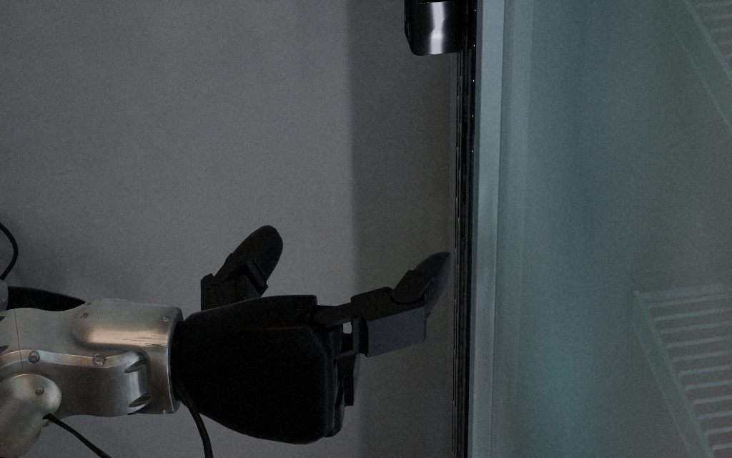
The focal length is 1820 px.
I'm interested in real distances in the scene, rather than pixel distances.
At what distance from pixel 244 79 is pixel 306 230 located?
6.98 inches

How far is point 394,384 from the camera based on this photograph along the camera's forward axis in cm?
180.9

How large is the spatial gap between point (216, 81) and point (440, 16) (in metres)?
0.339

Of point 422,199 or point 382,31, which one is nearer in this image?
point 382,31

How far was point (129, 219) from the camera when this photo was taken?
1.639 metres

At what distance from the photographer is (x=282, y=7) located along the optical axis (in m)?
1.528

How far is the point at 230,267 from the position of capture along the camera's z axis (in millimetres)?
1039

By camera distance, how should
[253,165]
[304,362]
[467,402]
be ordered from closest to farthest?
[304,362]
[467,402]
[253,165]

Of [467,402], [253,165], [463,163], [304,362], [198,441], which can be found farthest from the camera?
[198,441]

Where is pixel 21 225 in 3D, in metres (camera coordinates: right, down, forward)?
(-0.307, -0.003, 1.626)

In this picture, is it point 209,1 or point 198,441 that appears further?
point 198,441

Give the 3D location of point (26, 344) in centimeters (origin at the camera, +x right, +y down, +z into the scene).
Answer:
(-17.9, 6.1, 96.2)

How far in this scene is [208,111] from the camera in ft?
5.186

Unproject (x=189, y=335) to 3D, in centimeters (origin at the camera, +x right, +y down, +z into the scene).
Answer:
(-9.4, 5.7, 96.9)

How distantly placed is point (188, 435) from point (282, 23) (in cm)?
47.7

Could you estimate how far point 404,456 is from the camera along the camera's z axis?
1.872 m

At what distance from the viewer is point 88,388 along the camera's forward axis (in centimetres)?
97.3

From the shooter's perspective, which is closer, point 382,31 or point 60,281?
point 382,31

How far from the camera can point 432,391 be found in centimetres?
182.2

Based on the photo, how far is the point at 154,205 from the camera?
64.32 inches

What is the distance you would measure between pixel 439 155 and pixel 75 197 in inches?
12.88

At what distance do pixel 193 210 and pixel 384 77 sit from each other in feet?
0.703

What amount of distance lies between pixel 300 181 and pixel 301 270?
0.339 ft
